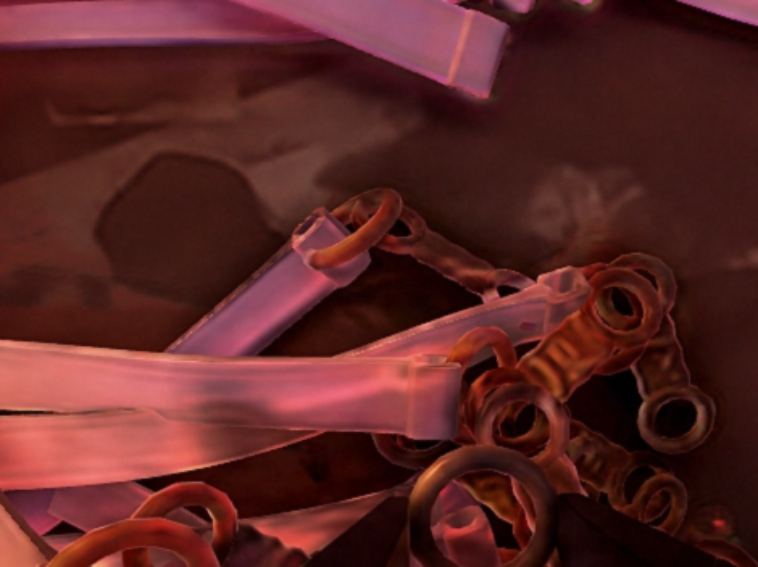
The side of the gripper that the double-ring connector at (660,355) is on is the right.
To line up on the double-ring connector at (660,355), the camera view shows the gripper should go up.
